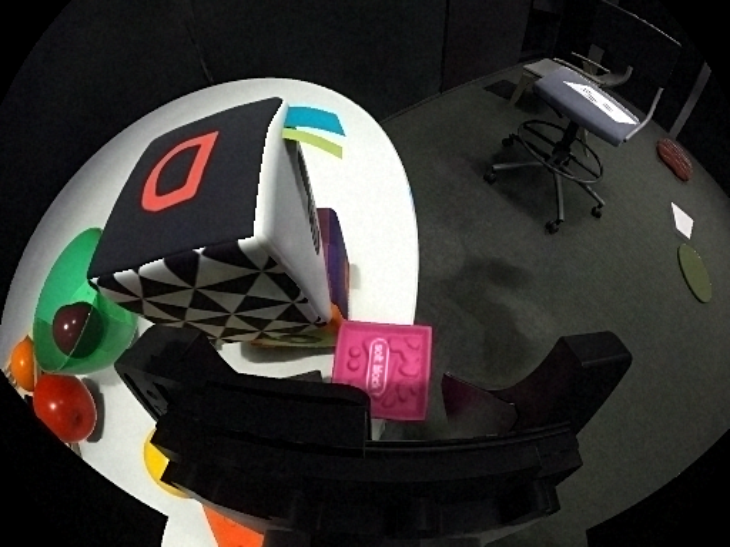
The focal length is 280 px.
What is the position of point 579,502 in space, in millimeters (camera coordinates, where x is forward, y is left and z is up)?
(551, -806, -859)

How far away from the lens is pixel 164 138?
0.298ft

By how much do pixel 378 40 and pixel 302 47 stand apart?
460mm

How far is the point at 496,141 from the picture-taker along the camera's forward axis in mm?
1444

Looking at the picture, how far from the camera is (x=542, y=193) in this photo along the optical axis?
1229 millimetres

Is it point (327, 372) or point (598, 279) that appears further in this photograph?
point (598, 279)

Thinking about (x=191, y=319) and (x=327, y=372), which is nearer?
(x=191, y=319)

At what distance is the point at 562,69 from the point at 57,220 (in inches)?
83.68

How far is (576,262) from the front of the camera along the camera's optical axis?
1.023m

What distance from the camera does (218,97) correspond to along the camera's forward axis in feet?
1.522

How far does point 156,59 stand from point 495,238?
4.895ft

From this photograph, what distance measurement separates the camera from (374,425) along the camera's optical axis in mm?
175

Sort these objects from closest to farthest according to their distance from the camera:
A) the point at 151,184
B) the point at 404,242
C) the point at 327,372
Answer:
the point at 151,184
the point at 327,372
the point at 404,242

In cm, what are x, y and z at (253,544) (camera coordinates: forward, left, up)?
(9.5, 6.5, -15.8)

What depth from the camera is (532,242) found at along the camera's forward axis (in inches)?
42.79

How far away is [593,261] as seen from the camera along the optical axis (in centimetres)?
101.8

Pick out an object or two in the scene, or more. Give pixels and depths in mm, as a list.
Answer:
- chair [551,84]: 778 mm
- pink block [405,348]: 150 mm
- dark brown toy fruit [64,325]: 120 mm

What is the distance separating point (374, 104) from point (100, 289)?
1.660 metres
